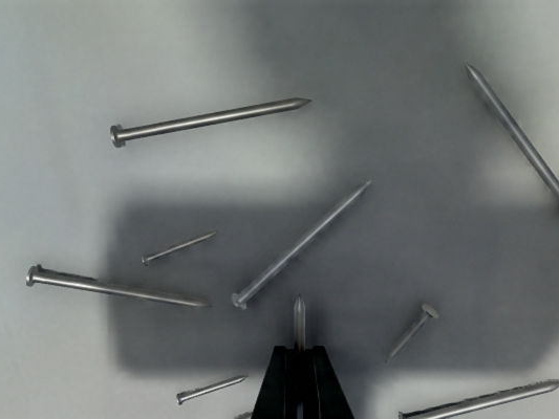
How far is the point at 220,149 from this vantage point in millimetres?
154

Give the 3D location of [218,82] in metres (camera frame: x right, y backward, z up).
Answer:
(-0.017, -0.148, 0.036)

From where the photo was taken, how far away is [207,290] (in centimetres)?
17.0

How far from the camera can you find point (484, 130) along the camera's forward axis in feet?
0.50

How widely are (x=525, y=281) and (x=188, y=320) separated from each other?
0.367 ft

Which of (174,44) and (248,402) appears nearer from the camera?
(174,44)

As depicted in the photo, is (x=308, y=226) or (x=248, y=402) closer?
(x=308, y=226)

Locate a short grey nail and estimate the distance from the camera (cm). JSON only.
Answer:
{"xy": [183, 246], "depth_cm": 16.2}

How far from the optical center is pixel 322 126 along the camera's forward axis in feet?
0.50

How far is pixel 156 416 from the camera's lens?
186 millimetres

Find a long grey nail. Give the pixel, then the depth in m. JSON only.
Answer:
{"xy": [243, 295], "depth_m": 0.165}

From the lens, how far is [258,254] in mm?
165

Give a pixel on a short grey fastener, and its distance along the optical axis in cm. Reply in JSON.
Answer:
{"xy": [401, 343], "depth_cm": 17.1}

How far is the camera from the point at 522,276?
0.17m

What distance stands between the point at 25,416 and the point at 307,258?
0.386 ft

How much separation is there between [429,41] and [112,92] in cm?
9.1

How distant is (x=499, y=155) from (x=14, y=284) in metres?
0.16

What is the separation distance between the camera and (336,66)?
146 millimetres

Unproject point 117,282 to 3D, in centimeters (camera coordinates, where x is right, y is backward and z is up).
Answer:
(-5.2, -16.9, -2.4)
